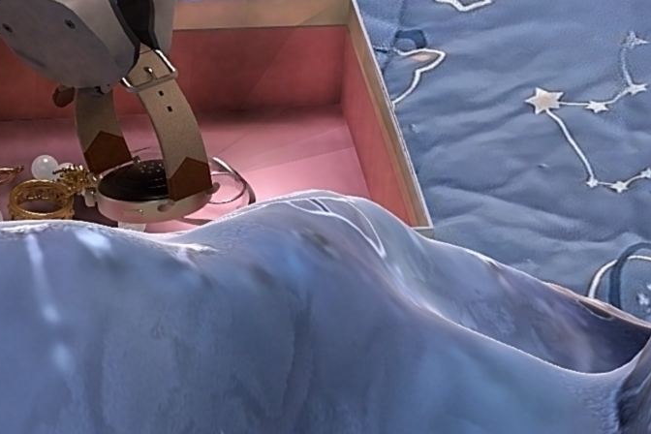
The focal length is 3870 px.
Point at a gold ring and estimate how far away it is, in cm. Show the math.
Position in the image: (37, 185)
Opposite edges: (8, 200), (73, 199)
Span in the image = sqrt((73 - 8)^2 + (200 - 199)^2) = 65 px
Actual span ≈ 2.3 cm
Distance from the camera = focal length * actual span / span in the image = 3870 * 2.3 / 65 = 136.9 cm
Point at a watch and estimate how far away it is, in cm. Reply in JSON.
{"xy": [99, 129], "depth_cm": 137.2}
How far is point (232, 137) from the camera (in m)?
1.455
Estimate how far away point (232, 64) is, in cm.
145.9
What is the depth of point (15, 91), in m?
1.449
